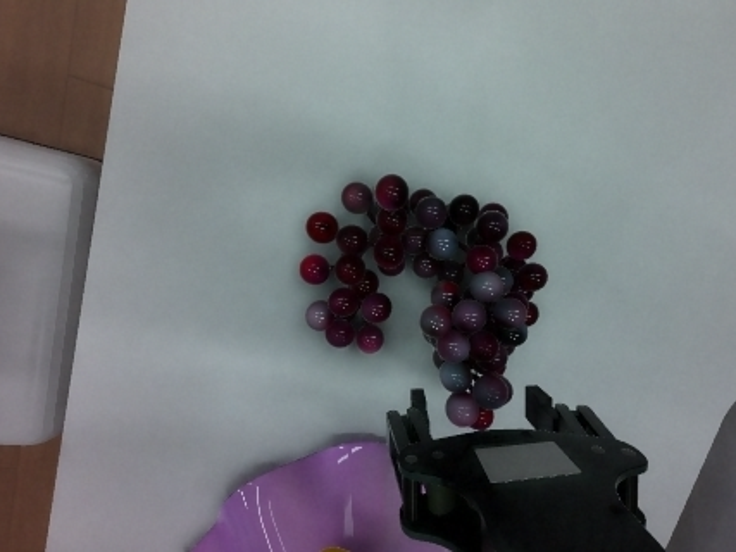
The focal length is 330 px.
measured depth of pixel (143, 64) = 0.169 m
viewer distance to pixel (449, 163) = 0.211 m
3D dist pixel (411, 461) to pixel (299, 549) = 0.131 m
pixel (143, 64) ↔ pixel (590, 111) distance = 0.271 m
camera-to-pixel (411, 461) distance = 0.120 m
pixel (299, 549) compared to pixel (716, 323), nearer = pixel (299, 549)
